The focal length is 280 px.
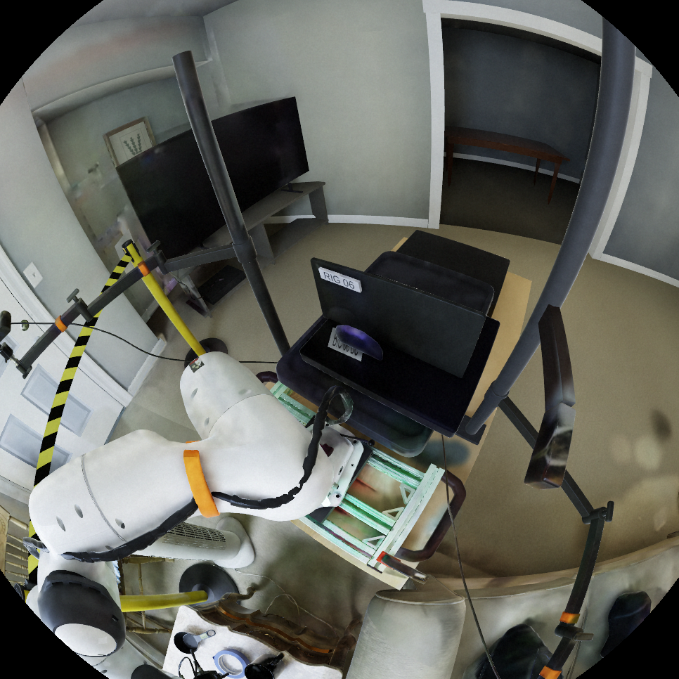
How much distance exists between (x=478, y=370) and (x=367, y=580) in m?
1.107

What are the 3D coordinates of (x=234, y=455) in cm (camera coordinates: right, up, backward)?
(-9.9, -11.0, -24.2)

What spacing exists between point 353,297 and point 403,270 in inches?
12.75

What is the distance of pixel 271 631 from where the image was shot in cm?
54.8

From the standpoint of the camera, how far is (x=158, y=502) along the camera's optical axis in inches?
7.85

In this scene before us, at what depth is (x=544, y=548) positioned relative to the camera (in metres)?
0.850

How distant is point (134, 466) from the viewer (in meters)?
0.201

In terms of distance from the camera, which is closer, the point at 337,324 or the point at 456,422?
the point at 456,422

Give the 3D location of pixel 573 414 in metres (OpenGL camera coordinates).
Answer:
(0.227, -0.073, -0.205)

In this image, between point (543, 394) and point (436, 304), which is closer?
point (436, 304)

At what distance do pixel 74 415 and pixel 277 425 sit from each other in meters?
1.946

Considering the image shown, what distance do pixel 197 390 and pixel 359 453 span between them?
1.361ft

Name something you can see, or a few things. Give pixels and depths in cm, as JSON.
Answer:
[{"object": "black rectangular panel", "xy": [436, 332], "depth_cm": 45.4}, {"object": "striped barrier", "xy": [74, 354], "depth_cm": 67.8}, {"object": "yellow pole", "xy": [158, 293], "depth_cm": 132.3}]

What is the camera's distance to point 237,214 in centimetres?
47.4

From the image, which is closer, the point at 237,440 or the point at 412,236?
the point at 237,440

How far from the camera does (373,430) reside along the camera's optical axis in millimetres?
495

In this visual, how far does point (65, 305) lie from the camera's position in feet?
3.731

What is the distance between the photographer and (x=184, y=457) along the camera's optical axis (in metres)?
0.219
